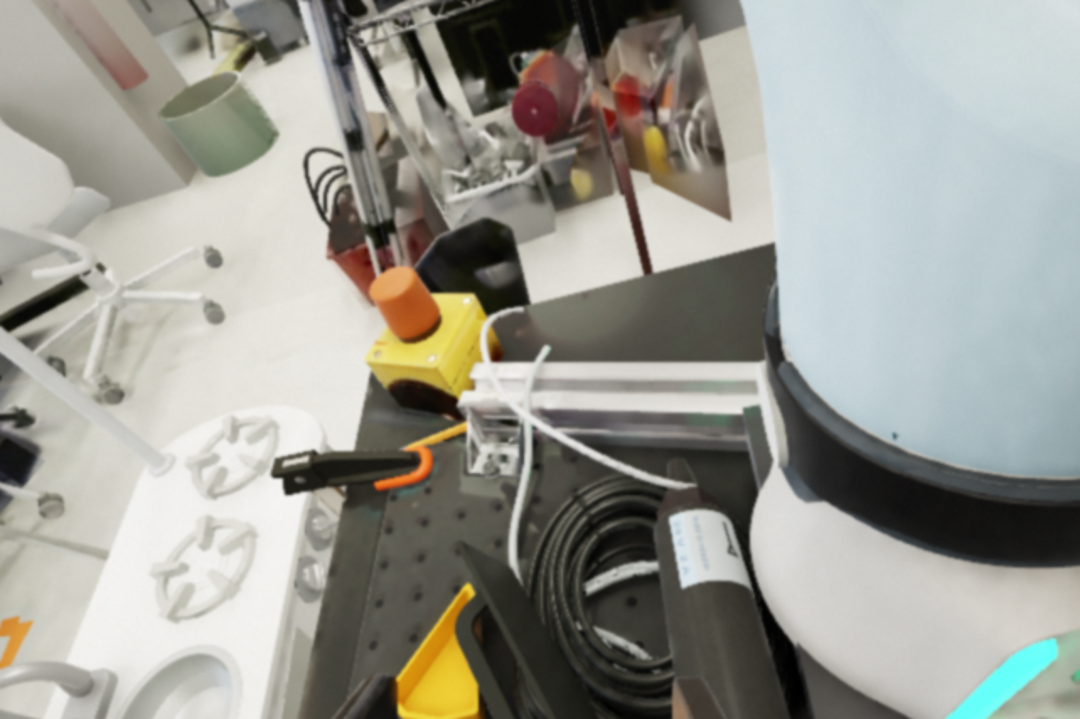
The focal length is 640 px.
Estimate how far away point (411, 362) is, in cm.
44.8
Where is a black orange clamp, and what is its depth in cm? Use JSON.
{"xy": [378, 467], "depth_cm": 44.1}
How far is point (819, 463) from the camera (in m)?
0.171
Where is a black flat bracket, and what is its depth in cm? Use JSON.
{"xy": [582, 718], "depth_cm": 28.0}
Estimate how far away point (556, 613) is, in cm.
33.1
